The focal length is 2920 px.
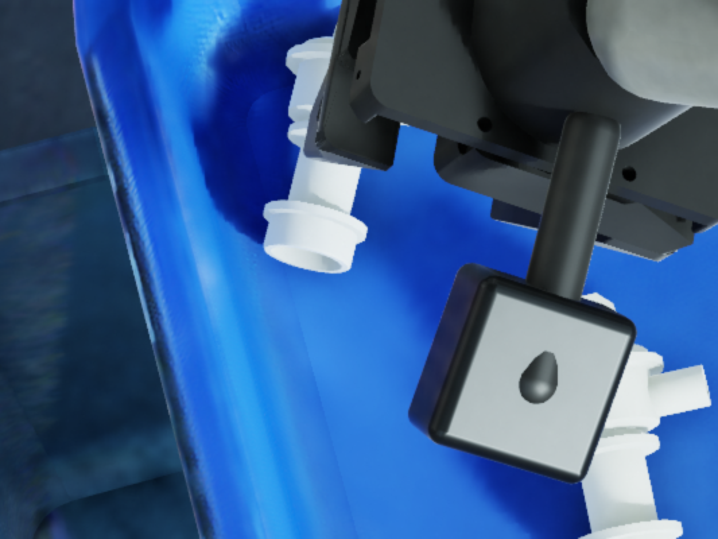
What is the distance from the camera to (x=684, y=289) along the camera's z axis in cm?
85.5

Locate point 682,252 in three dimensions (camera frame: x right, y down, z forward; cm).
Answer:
(9.5, -0.5, 85.9)

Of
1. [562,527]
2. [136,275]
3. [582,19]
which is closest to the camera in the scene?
[582,19]

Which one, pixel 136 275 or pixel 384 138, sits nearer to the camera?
pixel 384 138

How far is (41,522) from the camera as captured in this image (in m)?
1.08

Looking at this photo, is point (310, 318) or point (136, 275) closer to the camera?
point (136, 275)

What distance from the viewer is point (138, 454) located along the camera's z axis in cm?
105.9

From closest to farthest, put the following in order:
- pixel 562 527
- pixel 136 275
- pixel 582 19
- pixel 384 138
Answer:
pixel 582 19 < pixel 384 138 < pixel 136 275 < pixel 562 527

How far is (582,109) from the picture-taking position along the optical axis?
691mm

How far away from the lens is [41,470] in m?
1.05

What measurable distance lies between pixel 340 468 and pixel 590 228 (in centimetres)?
17.9

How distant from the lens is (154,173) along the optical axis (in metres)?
0.79

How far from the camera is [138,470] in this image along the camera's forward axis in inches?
42.26

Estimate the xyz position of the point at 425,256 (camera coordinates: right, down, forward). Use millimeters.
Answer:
(20, -4, 864)

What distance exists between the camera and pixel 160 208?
78.4cm

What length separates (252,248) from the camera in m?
0.87

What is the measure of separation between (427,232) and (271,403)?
71 millimetres

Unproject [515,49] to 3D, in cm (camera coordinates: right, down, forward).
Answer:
(3.7, -5.2, 69.4)

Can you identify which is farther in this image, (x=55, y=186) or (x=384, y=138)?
(x=55, y=186)

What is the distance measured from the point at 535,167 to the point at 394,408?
15.1 centimetres

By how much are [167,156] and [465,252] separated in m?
0.11

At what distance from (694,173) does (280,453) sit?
17.0cm

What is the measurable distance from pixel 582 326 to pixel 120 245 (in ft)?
0.82
